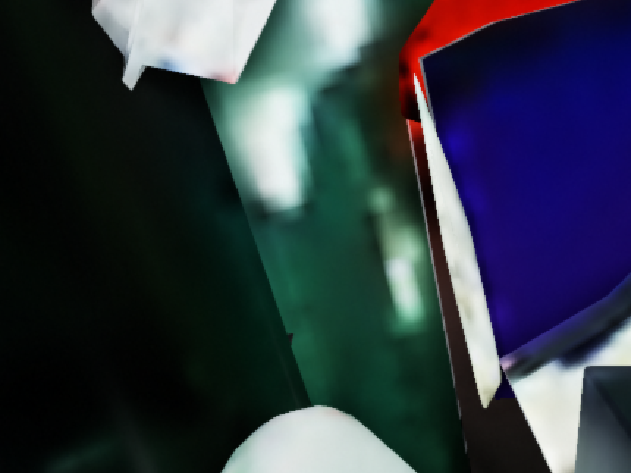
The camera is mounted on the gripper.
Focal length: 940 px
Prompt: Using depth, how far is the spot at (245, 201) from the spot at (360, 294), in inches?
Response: 2.0 inches.

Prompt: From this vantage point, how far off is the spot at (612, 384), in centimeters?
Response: 11.4 centimeters.

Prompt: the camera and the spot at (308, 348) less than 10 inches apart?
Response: No.

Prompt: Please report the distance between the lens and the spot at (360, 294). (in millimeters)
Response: 321 millimeters.

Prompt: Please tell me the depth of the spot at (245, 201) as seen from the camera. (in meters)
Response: 0.314 meters.

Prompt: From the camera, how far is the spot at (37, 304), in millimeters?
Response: 265 millimeters.

